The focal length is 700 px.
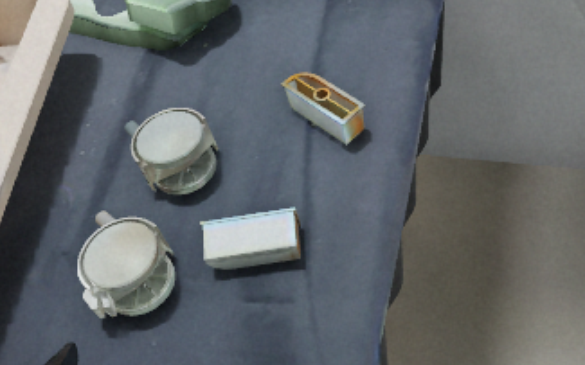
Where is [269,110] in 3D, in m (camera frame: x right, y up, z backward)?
(-0.016, 0.050, -0.483)

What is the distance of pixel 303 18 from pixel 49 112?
202mm

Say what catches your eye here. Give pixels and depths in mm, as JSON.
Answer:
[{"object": "white caster wheel", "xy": [117, 284], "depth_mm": 379}, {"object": "white block", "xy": [256, 231], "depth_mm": 405}]

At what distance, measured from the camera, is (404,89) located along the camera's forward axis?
47.8 centimetres

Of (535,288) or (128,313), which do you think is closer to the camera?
(128,313)

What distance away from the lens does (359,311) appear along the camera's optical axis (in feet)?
1.278

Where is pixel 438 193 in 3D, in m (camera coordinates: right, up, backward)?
(0.185, -0.014, -0.887)

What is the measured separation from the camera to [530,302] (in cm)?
78.5

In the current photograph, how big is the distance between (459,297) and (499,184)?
16.6 cm

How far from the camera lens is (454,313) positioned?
79.2 cm

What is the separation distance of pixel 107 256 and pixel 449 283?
0.515m

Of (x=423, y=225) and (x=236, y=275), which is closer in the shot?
(x=236, y=275)

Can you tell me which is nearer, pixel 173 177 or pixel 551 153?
pixel 173 177

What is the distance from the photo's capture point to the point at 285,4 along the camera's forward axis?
546mm

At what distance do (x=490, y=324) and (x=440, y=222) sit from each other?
142mm

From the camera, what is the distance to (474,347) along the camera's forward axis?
76.6 cm

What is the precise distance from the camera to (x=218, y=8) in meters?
0.517

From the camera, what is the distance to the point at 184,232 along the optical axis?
1.432 ft
